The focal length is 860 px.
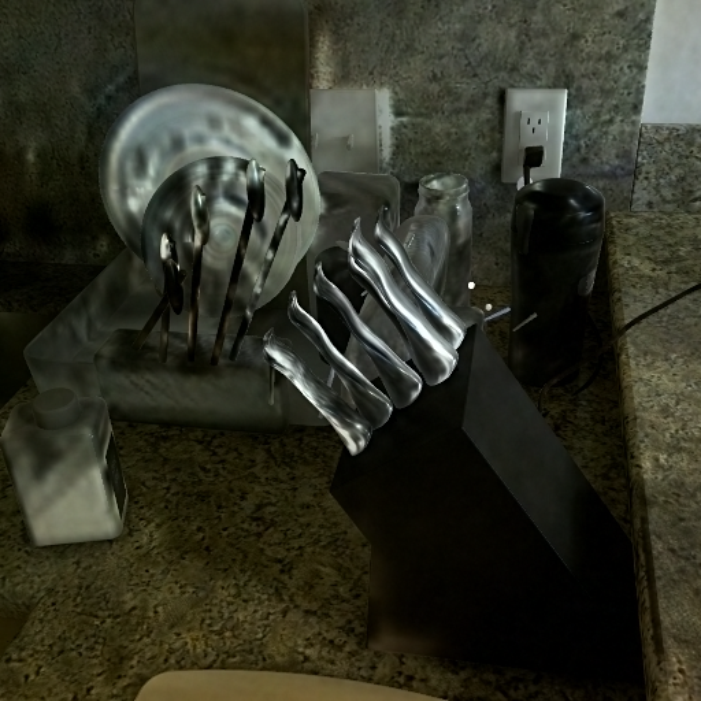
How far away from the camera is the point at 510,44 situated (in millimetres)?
989

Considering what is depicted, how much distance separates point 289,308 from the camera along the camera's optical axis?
55.0 centimetres

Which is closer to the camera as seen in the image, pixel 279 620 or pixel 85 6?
pixel 279 620

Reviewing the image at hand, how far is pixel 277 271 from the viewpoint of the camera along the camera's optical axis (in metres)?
0.941

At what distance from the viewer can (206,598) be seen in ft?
2.313

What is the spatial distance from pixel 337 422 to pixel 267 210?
410mm

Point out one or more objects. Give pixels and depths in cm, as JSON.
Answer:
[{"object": "knife", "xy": [356, 437], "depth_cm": 58.6}]

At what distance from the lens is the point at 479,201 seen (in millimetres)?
1096

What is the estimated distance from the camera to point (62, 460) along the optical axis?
0.719 metres

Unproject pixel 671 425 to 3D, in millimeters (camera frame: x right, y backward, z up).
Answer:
(259, -691, -60)

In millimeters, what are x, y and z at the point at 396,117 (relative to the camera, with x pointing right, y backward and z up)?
(57, -1060, 289)

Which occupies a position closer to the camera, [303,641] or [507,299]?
[303,641]

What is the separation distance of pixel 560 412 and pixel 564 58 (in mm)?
411

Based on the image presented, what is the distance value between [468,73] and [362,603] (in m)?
0.636

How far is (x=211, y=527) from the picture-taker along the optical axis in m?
0.777

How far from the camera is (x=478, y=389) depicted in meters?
0.578

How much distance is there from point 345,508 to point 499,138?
622 mm

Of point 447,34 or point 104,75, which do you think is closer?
point 447,34
